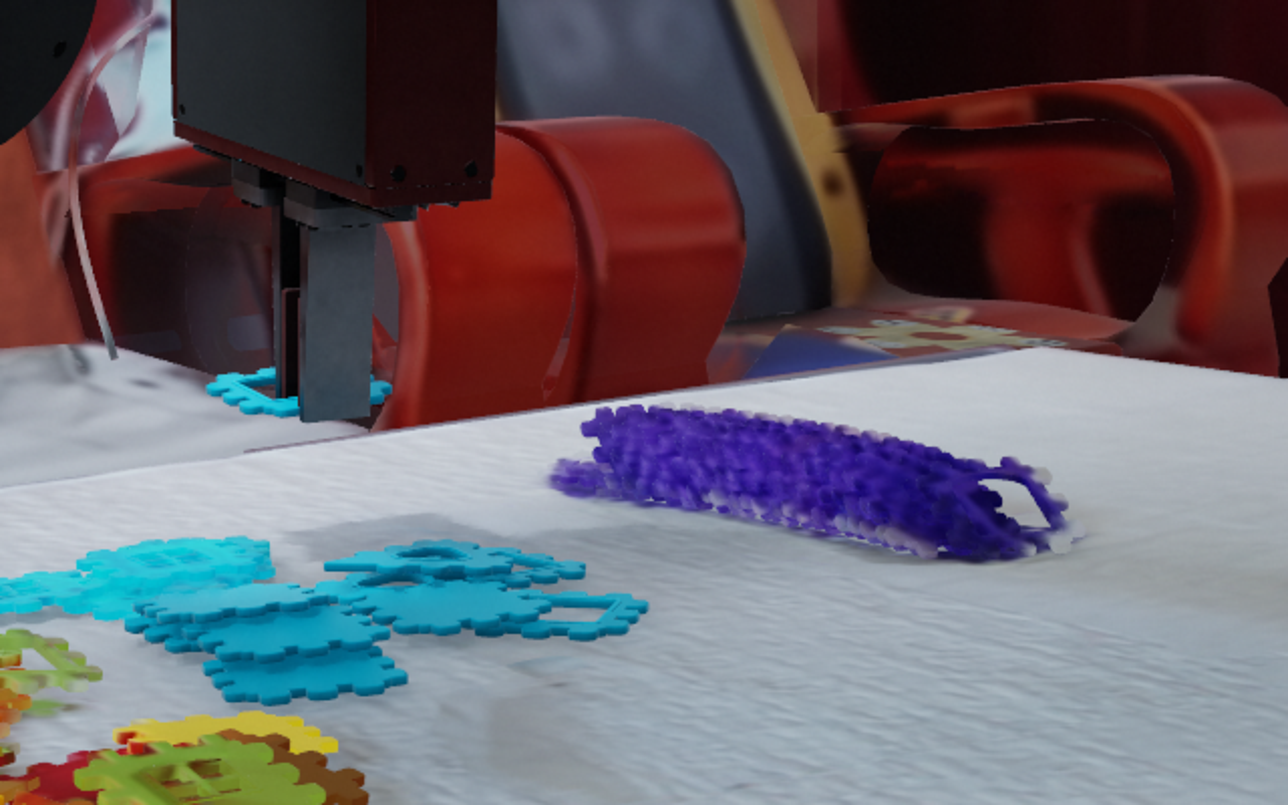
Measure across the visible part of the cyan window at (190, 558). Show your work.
True span ≈ 5.6 cm
Edge pixels: (92, 573), (245, 551)
Apparent span = √((245 − 92)² + (573 − 551)²) = 155 px
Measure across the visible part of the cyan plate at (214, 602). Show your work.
True span ≈ 5.8 cm
Edge pixels: (140, 613), (323, 592)
Apparent span = √((323 − 140)² + (613 − 592)²) = 184 px
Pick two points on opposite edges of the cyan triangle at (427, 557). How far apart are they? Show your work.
True span ≈ 5.2 cm
Edge pixels: (354, 557), (505, 557)
Apparent span = 505 − 354 = 151 px
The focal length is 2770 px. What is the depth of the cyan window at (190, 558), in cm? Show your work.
Distance = focal length × true span / apparent span = 2770 × 5.6 / 155 = 100.1 cm
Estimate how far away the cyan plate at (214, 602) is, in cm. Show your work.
Distance = focal length × true span / apparent span = 2770 × 5.8 / 184 = 87.3 cm
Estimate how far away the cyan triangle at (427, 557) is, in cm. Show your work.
Distance = focal length × true span / apparent span = 2770 × 5.2 / 151 = 95.4 cm
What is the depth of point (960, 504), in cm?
100.5
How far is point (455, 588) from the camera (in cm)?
92.4
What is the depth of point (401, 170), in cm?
85.4
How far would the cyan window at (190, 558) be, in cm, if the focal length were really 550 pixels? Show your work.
Distance = focal length × true span / apparent span = 550 × 5.6 / 155 = 19.9 cm
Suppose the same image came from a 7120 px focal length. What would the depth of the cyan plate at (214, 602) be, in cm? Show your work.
Distance = focal length × true span / apparent span = 7120 × 5.8 / 184 = 224.4 cm
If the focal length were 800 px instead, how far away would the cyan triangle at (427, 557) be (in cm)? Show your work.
Distance = focal length × true span / apparent span = 800 × 5.2 / 151 = 27.5 cm
